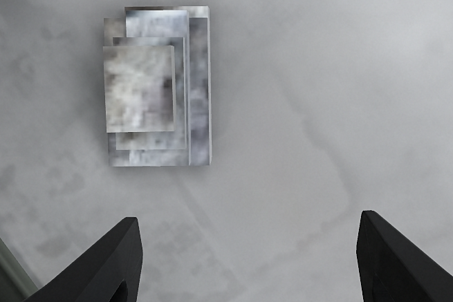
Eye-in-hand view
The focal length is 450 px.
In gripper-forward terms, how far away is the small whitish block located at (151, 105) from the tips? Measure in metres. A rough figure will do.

0.09 m

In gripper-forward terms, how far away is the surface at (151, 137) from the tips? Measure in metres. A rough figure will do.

0.09 m

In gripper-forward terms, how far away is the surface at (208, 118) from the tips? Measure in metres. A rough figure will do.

0.11 m

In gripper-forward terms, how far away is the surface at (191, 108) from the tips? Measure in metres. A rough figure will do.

0.11 m

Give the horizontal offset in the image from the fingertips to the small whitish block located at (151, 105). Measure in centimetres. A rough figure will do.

4 cm left

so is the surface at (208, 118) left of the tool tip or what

yep

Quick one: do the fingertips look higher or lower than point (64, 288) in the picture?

higher

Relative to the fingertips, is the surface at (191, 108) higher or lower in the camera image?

higher

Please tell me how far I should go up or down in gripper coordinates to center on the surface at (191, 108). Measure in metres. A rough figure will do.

0.03 m down

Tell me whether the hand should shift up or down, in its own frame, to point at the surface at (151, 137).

down

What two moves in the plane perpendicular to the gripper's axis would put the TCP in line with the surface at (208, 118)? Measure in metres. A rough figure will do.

0.02 m left / 0.03 m down

